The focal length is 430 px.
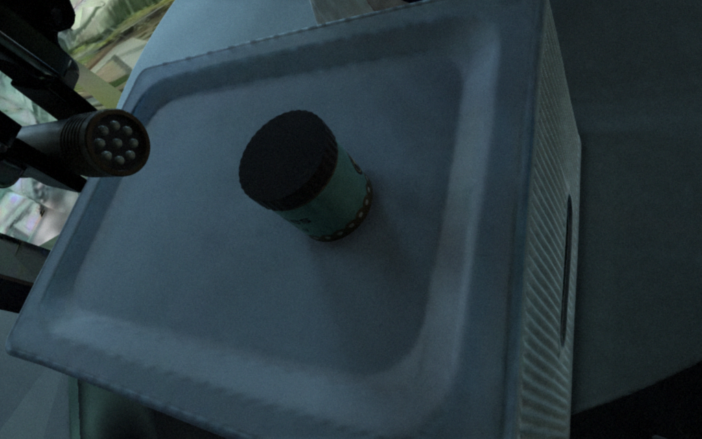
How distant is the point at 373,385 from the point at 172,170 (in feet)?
0.744

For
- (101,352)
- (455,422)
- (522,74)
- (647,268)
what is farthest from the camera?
(647,268)

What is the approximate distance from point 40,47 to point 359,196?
0.457 feet

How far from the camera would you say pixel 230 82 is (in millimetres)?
333

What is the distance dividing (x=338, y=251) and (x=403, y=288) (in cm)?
4.2

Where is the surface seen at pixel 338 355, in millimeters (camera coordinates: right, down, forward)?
(-6, 63, 199)

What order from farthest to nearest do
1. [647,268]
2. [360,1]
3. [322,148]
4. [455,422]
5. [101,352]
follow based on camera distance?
1. [360,1]
2. [647,268]
3. [101,352]
4. [322,148]
5. [455,422]

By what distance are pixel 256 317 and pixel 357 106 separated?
5.39 inches

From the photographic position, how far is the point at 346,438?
175 millimetres

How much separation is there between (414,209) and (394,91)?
81 millimetres

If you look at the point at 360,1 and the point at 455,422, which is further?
the point at 360,1

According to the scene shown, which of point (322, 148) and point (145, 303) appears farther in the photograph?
point (145, 303)

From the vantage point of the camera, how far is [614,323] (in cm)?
28.7

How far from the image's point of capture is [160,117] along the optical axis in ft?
1.189

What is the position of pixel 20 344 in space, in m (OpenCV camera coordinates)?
(-0.238, 0.090, 0.306)

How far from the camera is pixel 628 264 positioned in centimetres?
29.7

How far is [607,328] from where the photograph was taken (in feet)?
0.943

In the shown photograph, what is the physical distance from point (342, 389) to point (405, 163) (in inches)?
4.61

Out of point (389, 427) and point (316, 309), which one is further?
point (316, 309)

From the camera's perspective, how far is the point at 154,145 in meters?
0.348

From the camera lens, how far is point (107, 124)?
0.173 meters

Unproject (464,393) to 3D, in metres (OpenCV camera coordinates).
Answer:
(0.043, 0.066, 0.162)

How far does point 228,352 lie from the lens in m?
0.228
